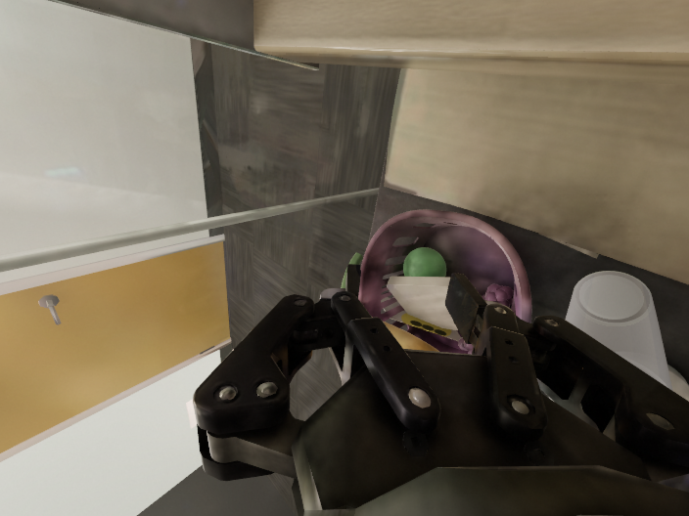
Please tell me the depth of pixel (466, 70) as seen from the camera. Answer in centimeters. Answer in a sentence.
Seen from the camera, pixel (466, 70) lies at a depth of 10.1 centimeters.
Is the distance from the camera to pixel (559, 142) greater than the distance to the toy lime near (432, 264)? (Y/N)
N
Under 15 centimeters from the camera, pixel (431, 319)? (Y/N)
N
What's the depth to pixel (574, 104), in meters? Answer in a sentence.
The depth of pixel (574, 104) is 0.224 meters.
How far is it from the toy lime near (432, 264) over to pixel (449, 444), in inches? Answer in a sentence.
Taking depth into account, the toy lime near (432, 264) and pixel (449, 444) are 9.8 inches apart.
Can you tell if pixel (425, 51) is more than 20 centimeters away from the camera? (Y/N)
N
